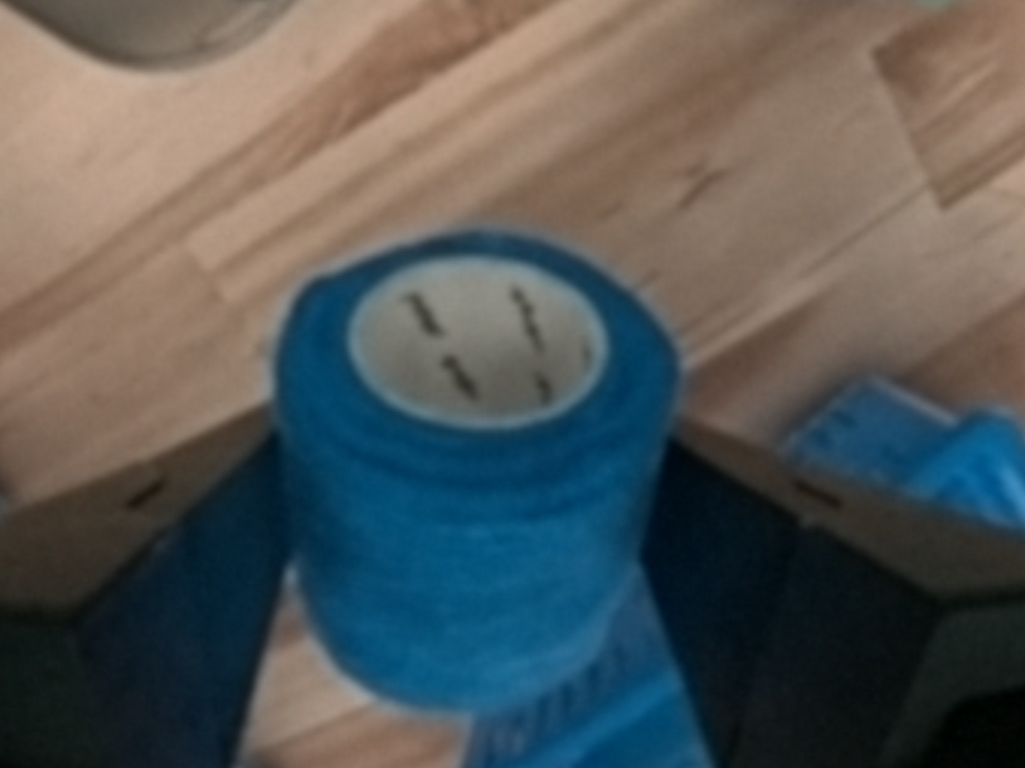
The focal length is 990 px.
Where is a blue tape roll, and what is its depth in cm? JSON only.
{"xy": [518, 551], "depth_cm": 9.8}
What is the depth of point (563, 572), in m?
0.104
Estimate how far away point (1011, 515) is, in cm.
19.1
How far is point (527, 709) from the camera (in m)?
0.213
